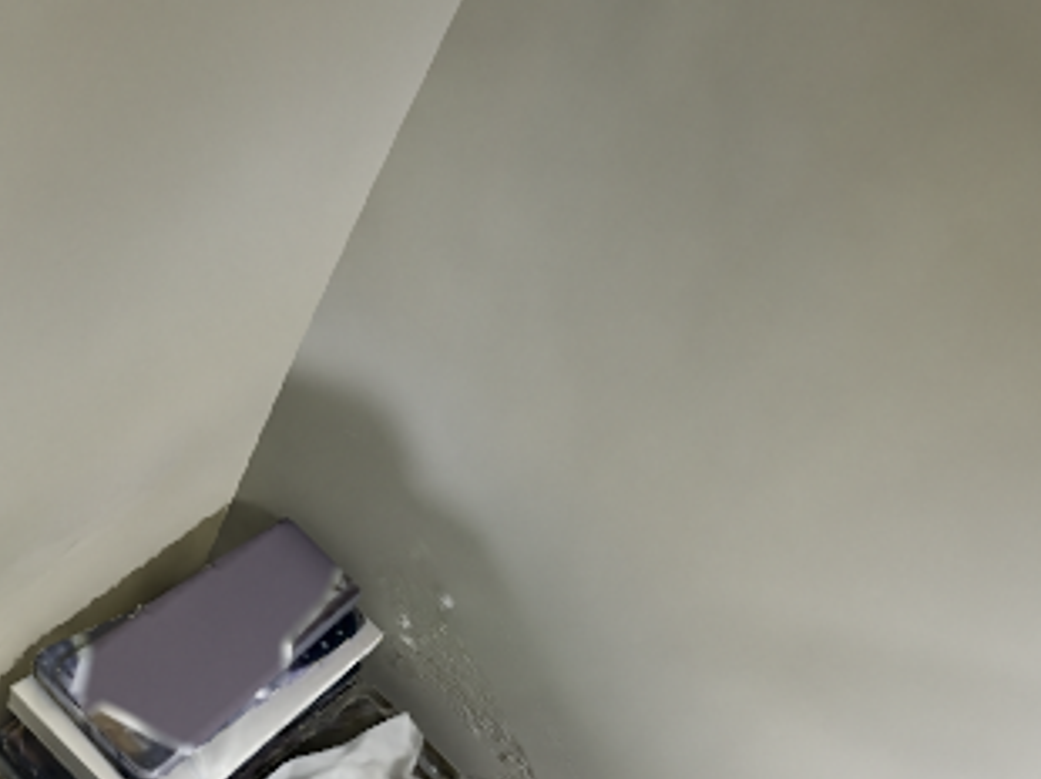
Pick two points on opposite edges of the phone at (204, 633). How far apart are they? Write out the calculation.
Physical size ≈ 5.9 cm
Edge pixels: (166, 591), (258, 692)
Size in pixels = √((258 - 166)² + (692 - 591)²) = 137 px
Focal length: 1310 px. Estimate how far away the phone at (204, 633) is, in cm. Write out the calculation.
Depth = focal length × physical size / size in pixels = 1310 × 5.9 / 137 = 56.4 cm
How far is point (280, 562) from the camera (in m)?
0.578
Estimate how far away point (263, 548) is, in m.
0.577
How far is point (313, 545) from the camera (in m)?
0.593
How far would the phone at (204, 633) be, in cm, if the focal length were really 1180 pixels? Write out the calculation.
Depth = focal length × physical size / size in pixels = 1180 × 5.9 / 137 = 50.8 cm
